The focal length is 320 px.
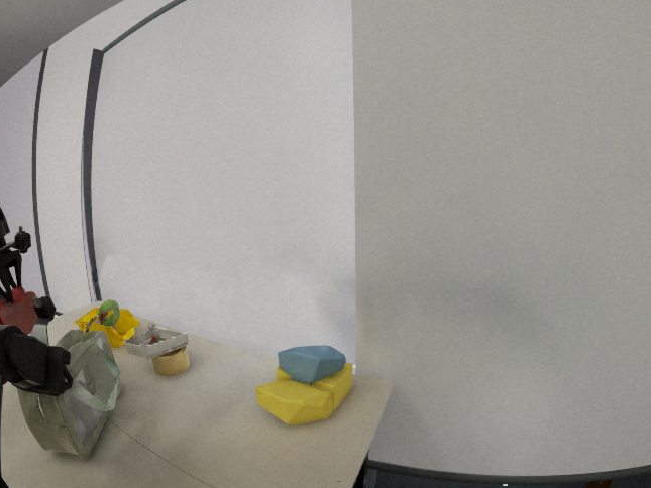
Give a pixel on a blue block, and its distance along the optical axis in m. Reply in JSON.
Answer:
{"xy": [304, 360], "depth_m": 0.551}

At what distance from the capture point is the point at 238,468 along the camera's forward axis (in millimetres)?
405

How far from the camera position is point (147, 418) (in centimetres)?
49.3

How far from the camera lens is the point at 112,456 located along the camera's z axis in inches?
14.86

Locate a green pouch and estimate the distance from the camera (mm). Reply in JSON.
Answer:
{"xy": [50, 420], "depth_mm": 316}

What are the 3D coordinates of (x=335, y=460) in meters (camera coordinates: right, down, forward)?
(0.011, 0.347, 0.430)

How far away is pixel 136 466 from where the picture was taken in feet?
1.216

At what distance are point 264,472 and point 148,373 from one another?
41.7 centimetres

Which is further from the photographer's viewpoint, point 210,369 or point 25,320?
point 210,369

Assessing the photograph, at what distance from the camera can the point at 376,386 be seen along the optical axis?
2.084 feet

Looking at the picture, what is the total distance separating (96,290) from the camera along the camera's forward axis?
1.409m

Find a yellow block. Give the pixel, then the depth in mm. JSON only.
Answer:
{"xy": [342, 379], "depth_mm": 582}

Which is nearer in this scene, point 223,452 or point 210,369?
point 223,452

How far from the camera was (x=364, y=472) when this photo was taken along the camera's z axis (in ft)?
2.262

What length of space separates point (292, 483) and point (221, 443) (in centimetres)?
15.2

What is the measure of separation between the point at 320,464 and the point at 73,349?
469mm

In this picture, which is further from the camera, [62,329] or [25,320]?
[62,329]

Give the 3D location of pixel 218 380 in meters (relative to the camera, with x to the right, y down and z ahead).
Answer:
(-0.246, 0.307, 0.652)

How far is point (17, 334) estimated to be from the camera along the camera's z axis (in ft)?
0.790

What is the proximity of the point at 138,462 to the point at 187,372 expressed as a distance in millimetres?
298
